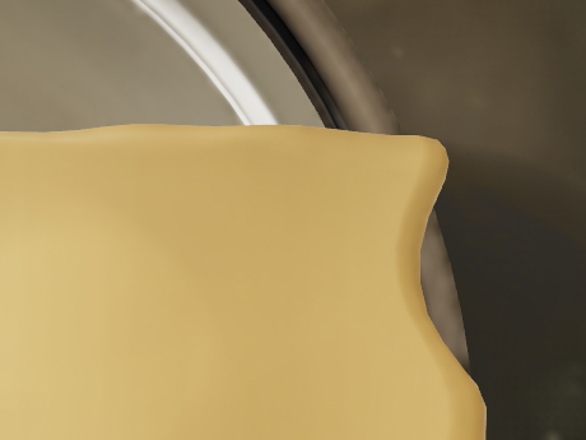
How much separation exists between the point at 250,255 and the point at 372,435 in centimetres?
2.3

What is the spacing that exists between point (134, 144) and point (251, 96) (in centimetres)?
10.1

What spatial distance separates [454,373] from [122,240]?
0.038 m

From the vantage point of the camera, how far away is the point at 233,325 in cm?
13.0

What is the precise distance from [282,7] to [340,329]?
95mm

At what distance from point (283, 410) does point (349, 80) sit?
93 millimetres

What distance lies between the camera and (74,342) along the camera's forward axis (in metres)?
0.129

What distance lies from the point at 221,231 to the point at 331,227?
0.012 m

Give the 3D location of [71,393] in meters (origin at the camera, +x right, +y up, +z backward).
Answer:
(-0.023, -0.018, -0.128)

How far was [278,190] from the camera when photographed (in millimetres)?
133

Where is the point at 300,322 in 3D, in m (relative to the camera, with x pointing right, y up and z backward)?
(0.001, -0.011, -0.131)

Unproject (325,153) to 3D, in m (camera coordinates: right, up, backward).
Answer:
(0.003, 0.007, -0.134)

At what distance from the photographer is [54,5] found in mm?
262

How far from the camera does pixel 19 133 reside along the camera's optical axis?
132mm

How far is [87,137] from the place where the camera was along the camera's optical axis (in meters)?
0.132

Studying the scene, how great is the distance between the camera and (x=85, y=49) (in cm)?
27.2

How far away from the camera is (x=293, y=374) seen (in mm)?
130

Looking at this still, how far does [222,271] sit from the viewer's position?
13.1 cm
